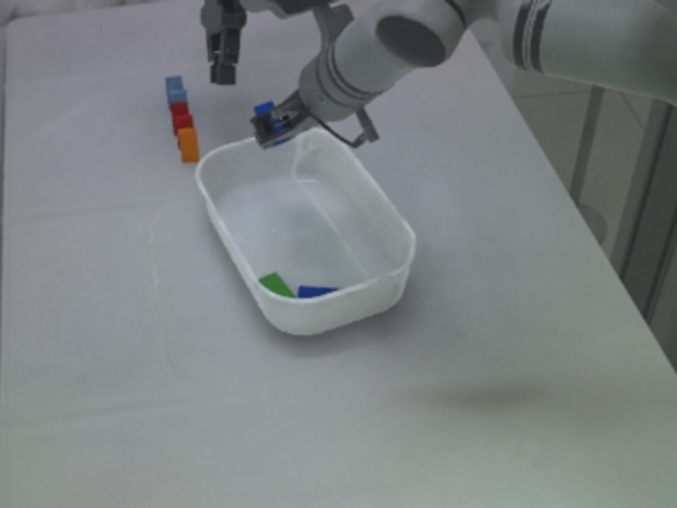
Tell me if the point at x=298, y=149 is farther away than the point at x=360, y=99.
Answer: Yes
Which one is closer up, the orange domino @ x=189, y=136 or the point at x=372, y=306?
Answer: point at x=372, y=306
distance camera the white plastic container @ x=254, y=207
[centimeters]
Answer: 108.0
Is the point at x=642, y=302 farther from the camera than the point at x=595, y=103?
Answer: No
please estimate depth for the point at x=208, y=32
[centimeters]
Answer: 106.0
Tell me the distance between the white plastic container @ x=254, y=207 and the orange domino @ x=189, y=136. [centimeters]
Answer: 11.3
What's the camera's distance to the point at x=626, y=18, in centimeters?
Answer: 61.0
